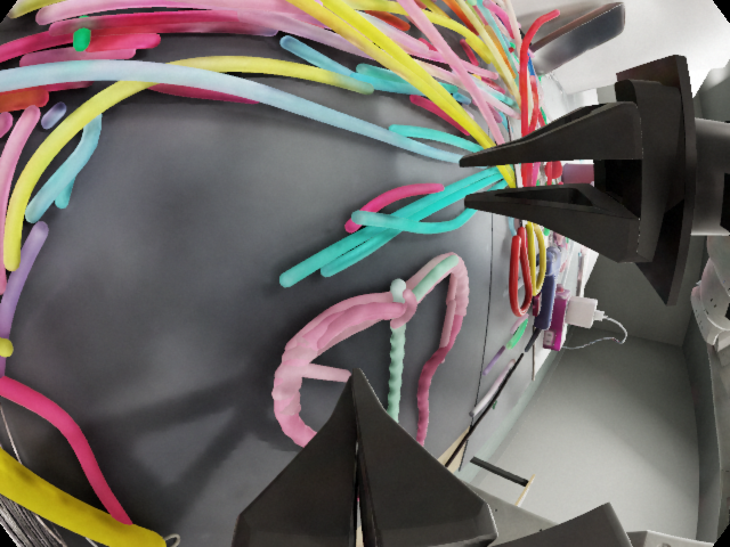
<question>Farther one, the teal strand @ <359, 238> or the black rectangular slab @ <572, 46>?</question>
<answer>the black rectangular slab</answer>
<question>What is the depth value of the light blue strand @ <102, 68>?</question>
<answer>4.8 cm</answer>
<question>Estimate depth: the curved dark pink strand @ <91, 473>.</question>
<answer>6.1 cm</answer>
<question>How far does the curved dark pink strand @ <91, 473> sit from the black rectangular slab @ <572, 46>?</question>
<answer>55.1 cm</answer>
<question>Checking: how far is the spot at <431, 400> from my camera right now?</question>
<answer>22.1 cm</answer>
